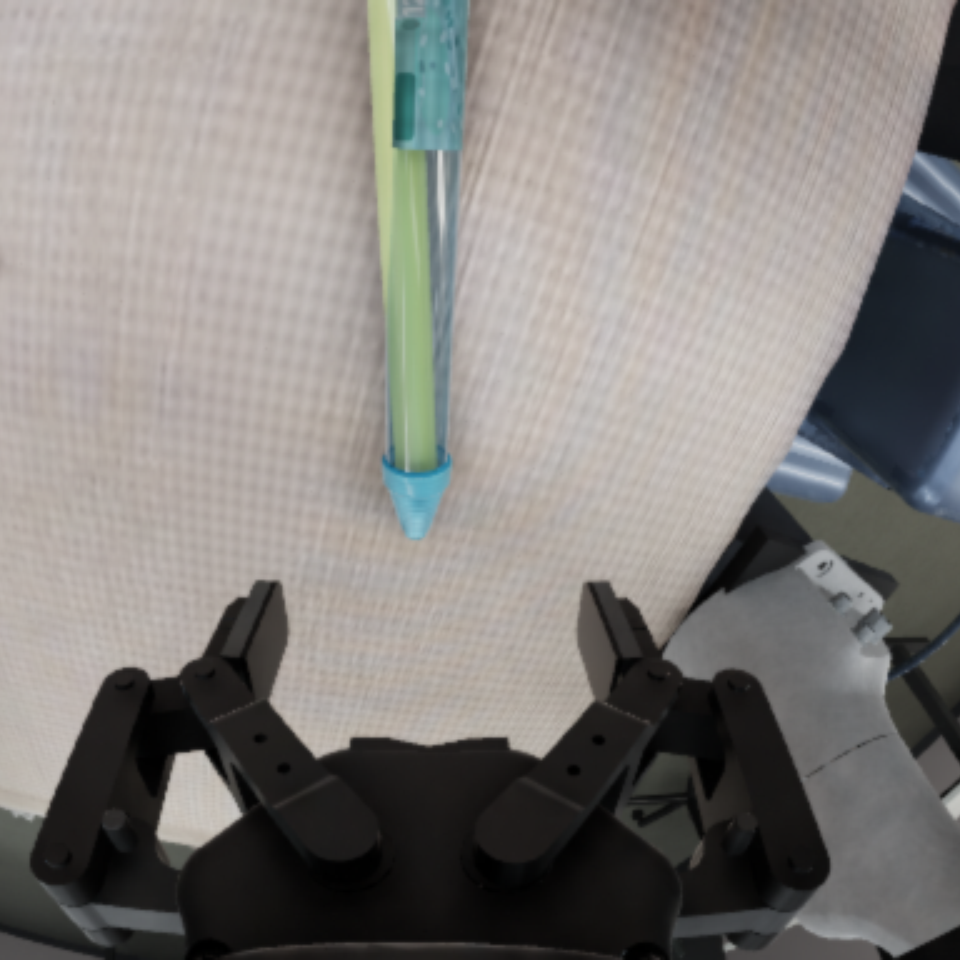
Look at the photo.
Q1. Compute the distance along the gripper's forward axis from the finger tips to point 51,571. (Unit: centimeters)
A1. About 11.3 cm

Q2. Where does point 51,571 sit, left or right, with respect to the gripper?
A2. Left

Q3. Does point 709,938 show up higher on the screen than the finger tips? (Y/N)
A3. N

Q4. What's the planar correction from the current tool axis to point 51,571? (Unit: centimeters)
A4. Left by 22.8 cm, down by 6.8 cm

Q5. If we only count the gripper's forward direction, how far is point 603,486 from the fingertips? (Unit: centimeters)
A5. About 14.5 cm

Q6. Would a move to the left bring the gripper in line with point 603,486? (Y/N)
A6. N

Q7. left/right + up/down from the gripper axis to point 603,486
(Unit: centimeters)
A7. Right by 9.2 cm, down by 2.6 cm

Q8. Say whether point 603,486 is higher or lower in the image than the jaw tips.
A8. Higher

